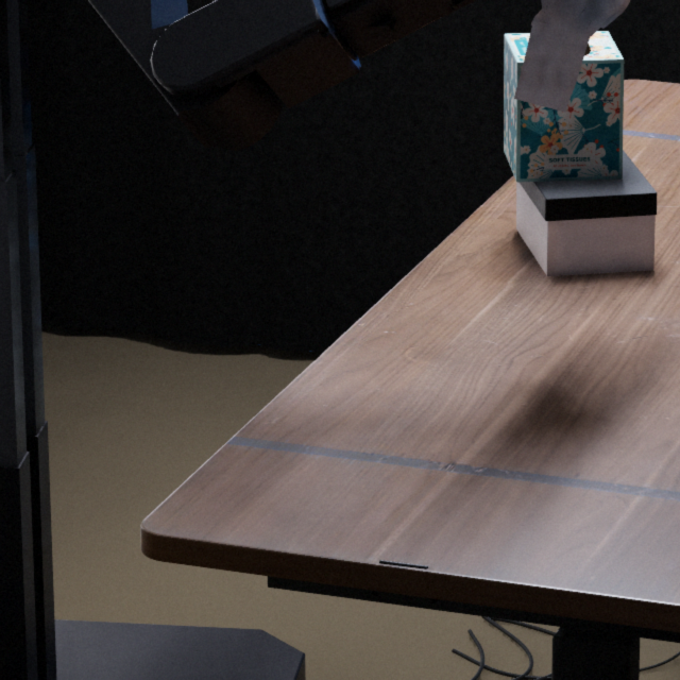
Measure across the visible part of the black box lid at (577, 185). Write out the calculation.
Real span ~ 13.4 cm
Endpoints: (523, 189), (649, 182)
Span in pixels = sqrt((649 - 523)**2 + (189 - 182)**2) = 126 px
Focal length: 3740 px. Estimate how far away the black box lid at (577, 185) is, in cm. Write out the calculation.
Depth = focal length * real span / span in pixels = 3740 * 13.4 / 126 = 397.7 cm
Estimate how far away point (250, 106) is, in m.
3.472
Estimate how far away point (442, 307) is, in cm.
376.3
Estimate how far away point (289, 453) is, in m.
3.390
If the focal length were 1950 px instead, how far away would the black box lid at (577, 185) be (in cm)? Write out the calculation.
Depth = focal length * real span / span in pixels = 1950 * 13.4 / 126 = 207.4 cm
